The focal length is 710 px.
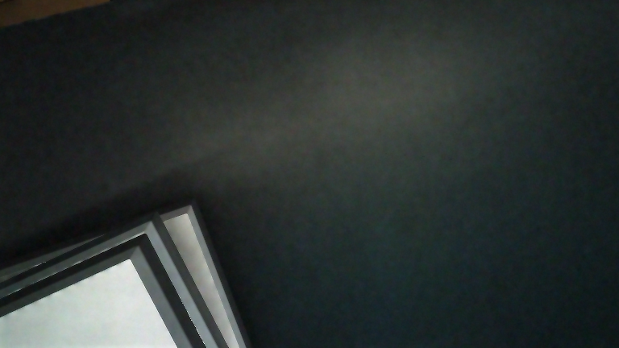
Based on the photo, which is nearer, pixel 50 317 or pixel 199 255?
pixel 50 317

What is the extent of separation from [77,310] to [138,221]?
1.86 inches

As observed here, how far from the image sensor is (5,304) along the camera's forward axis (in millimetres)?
195

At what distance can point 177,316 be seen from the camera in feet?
0.654

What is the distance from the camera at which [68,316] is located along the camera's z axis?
0.184 m

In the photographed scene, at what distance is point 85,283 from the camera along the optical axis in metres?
0.183

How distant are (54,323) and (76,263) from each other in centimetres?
2.6

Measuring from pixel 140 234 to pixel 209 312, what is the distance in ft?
0.147

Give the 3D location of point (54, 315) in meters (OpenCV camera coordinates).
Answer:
(-0.066, 0.037, 0.184)

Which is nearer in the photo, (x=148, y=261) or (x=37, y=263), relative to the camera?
(x=148, y=261)

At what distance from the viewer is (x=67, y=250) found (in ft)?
0.775

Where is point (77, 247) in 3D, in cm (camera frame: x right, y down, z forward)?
(-7.5, 2.4, 22.9)

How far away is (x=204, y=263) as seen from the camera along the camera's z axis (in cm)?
23.4

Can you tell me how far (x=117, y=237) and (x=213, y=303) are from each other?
4.2cm

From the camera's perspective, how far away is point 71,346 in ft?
0.609

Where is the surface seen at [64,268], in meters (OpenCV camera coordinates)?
(-0.071, 0.028, 0.207)

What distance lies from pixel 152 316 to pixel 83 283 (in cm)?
2.0

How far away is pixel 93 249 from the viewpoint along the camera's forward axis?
0.701ft

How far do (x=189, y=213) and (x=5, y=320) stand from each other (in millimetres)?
68

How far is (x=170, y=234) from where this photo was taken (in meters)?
0.232

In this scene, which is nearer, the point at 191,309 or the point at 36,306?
the point at 36,306
